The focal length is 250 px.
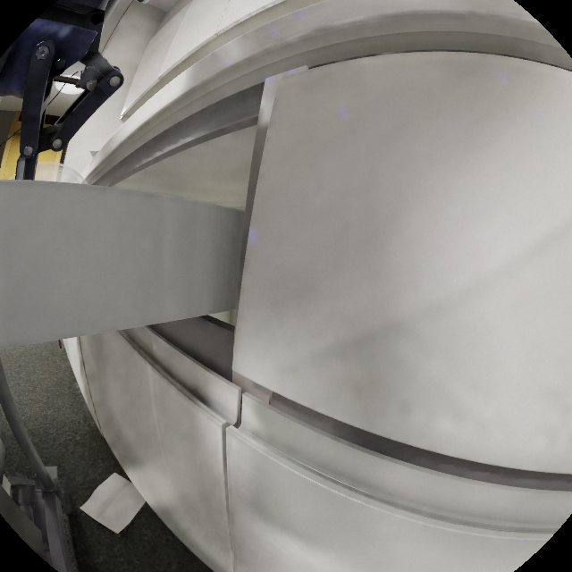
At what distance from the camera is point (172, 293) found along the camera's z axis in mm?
134

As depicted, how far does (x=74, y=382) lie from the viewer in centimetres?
89.6

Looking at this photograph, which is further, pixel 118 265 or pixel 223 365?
pixel 223 365

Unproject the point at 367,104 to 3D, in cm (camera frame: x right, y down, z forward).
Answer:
(3.3, -7.4, 8.0)

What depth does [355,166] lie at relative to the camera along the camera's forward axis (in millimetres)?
87

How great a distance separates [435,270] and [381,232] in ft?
0.077

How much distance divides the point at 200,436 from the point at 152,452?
17.1 cm

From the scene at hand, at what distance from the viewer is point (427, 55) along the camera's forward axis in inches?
2.40

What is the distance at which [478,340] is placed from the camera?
6.6 centimetres

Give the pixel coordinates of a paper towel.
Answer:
(126,500)

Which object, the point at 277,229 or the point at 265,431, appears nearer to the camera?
the point at 277,229

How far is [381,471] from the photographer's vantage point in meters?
0.097

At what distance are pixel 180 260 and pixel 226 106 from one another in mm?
123

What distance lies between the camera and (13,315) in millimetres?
62

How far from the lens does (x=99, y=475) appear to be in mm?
485

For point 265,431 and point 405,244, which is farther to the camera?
point 265,431

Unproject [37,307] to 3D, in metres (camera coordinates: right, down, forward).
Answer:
(-0.109, 0.009, 0.071)

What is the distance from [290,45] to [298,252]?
11.8 cm
